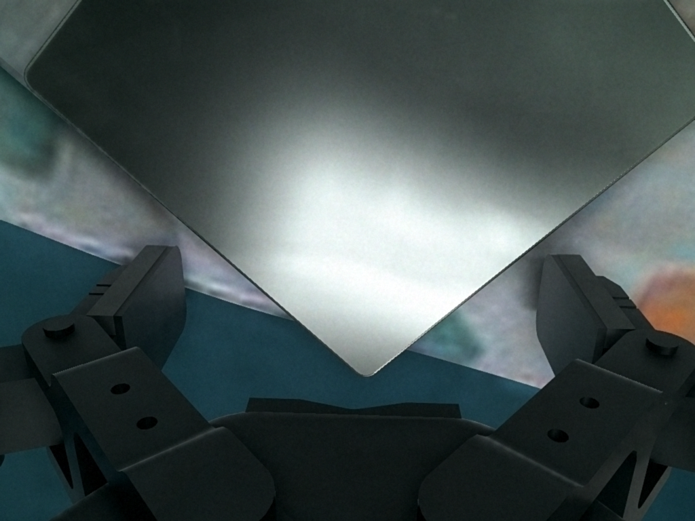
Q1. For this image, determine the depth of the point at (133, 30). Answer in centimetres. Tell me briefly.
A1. Measured from the camera, the point at (133, 30) is 12.0 cm away.

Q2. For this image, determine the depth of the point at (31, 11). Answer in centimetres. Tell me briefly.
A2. Measured from the camera, the point at (31, 11) is 12.5 cm away.

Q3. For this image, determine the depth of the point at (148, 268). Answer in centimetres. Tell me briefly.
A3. Measured from the camera, the point at (148, 268) is 13.4 cm away.

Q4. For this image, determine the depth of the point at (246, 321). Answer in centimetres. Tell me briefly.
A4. Measured from the camera, the point at (246, 321) is 16.4 cm away.

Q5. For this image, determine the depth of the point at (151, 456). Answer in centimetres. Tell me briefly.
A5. Measured from the camera, the point at (151, 456) is 7.1 cm away.

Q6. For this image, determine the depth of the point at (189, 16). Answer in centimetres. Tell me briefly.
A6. Measured from the camera, the point at (189, 16) is 11.9 cm away.

